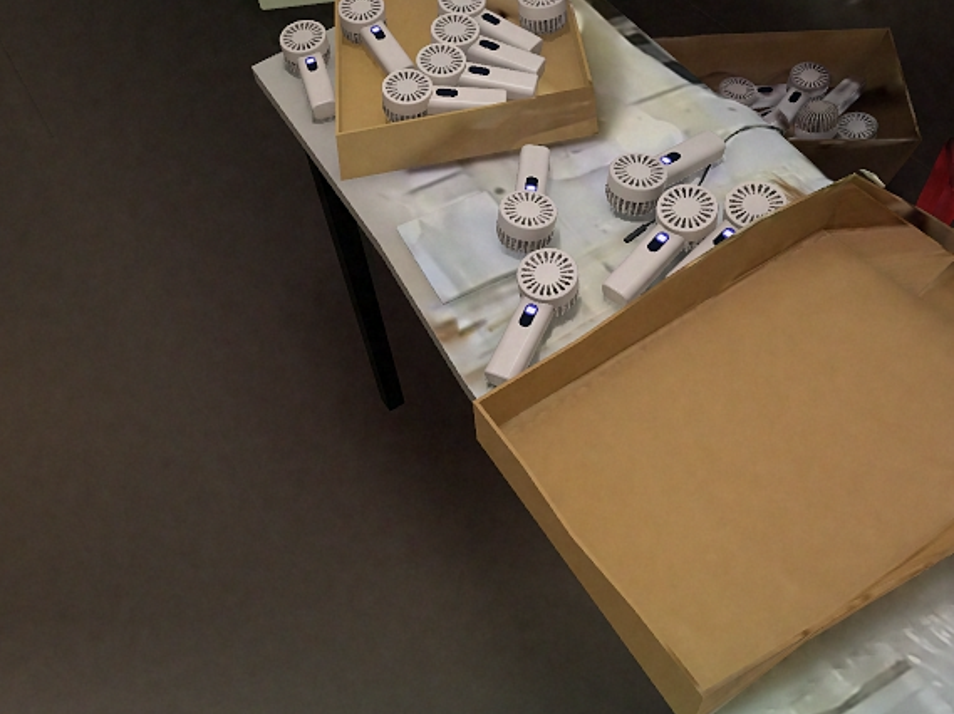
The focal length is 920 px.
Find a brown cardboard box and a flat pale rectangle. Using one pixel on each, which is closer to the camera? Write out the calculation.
Brown cardboard box: at (765, 357), depth ≈ 85.0 cm
Flat pale rectangle: at (446, 243), depth ≈ 97.9 cm
Compare the depths: 85.0 < 97.9
Answer: brown cardboard box
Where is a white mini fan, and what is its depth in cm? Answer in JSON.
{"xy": [366, 12], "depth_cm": 115.1}
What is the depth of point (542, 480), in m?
0.808
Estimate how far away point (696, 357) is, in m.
0.859
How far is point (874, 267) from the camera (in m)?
0.892
